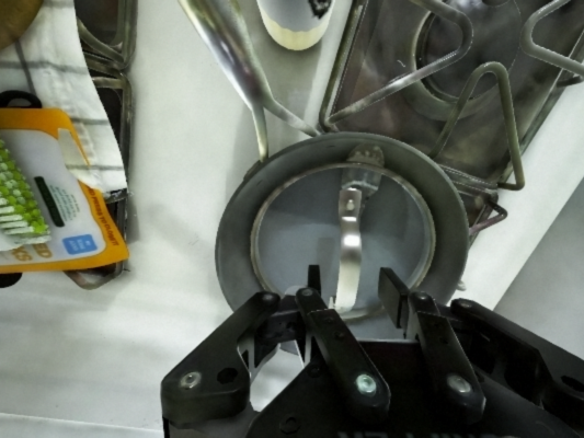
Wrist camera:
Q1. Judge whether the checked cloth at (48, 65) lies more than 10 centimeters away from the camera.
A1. yes

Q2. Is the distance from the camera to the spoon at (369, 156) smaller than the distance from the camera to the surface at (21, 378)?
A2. yes

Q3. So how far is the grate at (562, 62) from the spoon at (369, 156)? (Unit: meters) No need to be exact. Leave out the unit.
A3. 0.18

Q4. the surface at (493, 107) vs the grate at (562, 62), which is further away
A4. surface at (493, 107)

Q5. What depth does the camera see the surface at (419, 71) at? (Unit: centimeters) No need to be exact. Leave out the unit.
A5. 18

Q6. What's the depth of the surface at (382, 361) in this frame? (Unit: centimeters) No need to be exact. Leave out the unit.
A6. 8

